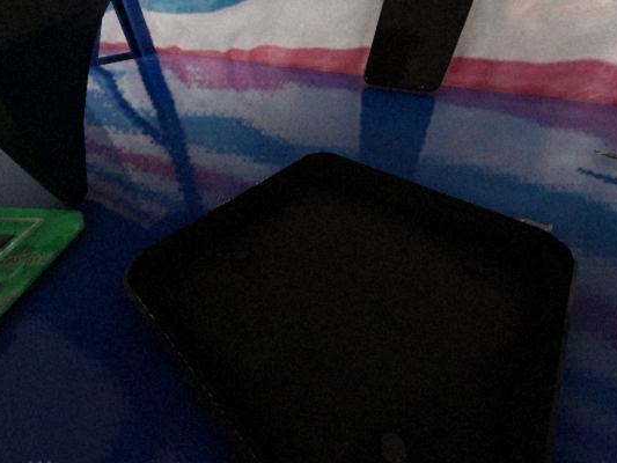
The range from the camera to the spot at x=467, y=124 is twenty centimetres.
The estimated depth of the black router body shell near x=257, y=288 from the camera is nine centimetres.
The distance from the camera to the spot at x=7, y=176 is fifteen centimetres.
